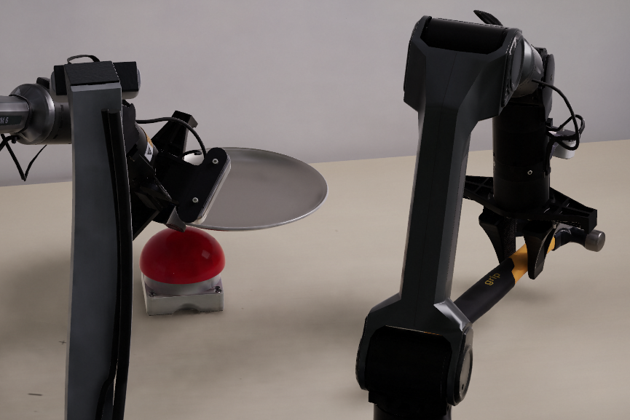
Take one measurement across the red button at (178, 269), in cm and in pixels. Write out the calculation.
Actual size ≈ 8.7 cm
Edges: (141, 272), (224, 267)
Size in pixels = √((224 - 141)² + (272 - 267)²) = 83 px
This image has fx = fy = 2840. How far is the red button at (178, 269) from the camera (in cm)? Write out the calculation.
Distance from the camera = focal length × actual size / size in pixels = 2840 × 8.7 / 83 = 297.7 cm
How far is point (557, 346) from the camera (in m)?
2.93
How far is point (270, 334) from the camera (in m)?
2.95
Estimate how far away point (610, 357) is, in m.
2.91
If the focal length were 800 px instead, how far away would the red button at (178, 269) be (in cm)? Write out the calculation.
Distance from the camera = focal length × actual size / size in pixels = 800 × 8.7 / 83 = 83.9 cm
